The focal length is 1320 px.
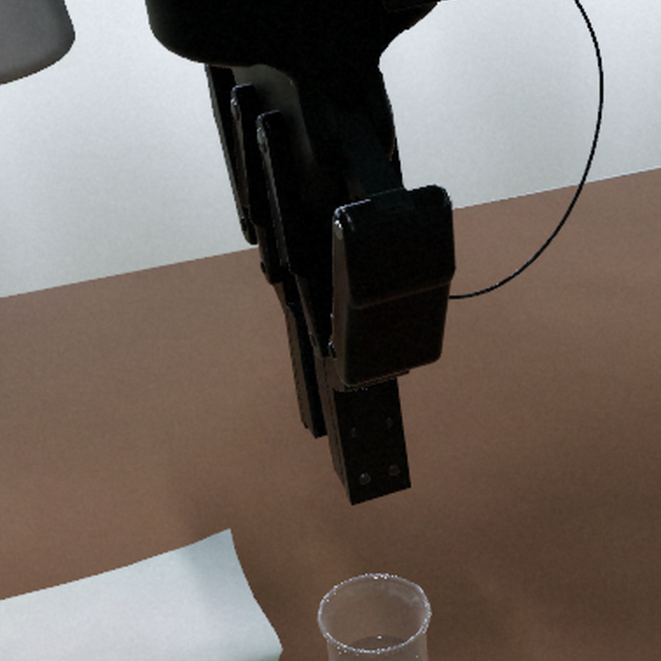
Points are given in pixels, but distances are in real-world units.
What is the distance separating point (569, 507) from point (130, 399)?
230 millimetres

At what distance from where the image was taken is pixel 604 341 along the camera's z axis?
26.22 inches

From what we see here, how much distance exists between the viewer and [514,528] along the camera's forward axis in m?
0.550

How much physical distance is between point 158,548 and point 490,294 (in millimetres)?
251

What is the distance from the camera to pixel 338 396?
0.373 m

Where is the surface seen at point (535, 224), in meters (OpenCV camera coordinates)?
(0.121, -0.062, 0.781)

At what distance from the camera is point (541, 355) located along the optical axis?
660 millimetres

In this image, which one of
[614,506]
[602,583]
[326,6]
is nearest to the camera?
[326,6]

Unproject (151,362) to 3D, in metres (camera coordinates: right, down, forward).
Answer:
(-0.094, 0.017, 0.688)

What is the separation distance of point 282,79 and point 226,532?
0.146 m

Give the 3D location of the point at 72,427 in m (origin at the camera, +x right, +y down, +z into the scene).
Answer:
(-0.127, 0.048, 0.643)

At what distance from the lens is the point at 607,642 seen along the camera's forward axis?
1.609 ft

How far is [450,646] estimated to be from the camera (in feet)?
1.626

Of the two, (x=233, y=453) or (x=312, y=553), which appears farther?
(x=233, y=453)

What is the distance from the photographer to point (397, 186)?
0.308m

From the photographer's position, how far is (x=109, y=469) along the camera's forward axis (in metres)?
0.611

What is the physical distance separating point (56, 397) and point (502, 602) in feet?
0.879

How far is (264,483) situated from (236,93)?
269mm

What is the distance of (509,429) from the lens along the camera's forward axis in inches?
24.01

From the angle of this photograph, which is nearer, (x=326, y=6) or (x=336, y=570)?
(x=326, y=6)

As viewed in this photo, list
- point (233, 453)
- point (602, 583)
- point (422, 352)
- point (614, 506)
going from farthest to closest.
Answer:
point (233, 453)
point (614, 506)
point (602, 583)
point (422, 352)

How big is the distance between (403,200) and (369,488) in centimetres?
11.7

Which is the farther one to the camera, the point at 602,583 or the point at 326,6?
the point at 602,583
